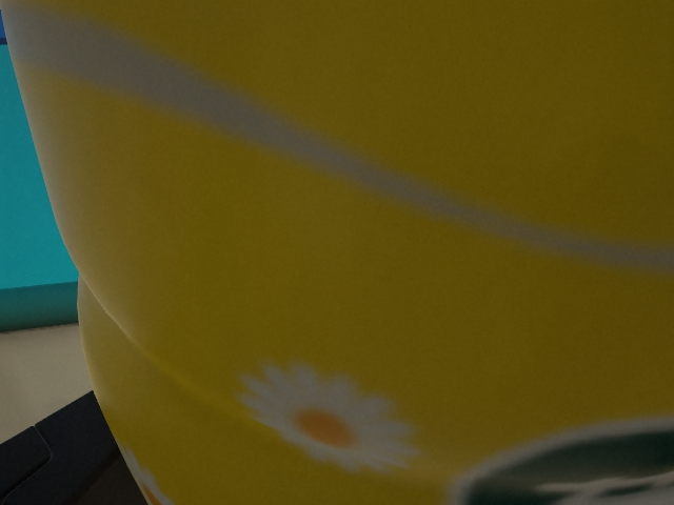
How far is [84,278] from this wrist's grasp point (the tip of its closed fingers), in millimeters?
71

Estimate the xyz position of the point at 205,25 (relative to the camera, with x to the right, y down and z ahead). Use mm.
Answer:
(-5, -8, 29)

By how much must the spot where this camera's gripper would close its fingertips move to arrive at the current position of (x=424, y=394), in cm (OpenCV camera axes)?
(-0.3, -1.1, -7.8)

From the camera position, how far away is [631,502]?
0.043m

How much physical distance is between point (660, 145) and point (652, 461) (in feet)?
0.060

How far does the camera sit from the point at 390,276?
0.032 m

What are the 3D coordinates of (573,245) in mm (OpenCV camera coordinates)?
(9, 0, 29)

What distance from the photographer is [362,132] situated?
28 millimetres

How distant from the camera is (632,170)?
0.027 meters

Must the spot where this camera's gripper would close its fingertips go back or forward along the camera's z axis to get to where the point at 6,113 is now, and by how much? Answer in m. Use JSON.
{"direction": "forward", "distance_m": 0.240}

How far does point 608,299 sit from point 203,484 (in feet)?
0.092

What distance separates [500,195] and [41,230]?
0.288 metres

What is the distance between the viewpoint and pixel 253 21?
28 millimetres

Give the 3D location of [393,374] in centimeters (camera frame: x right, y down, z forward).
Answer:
(0.3, 0.5, 3.5)

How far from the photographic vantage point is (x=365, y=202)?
0.098ft

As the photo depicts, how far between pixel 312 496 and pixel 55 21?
0.028 metres

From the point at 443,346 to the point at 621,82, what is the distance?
13 mm

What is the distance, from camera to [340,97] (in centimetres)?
2.8

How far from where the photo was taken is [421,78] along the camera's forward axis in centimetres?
2.7

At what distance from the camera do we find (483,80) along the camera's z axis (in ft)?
0.086
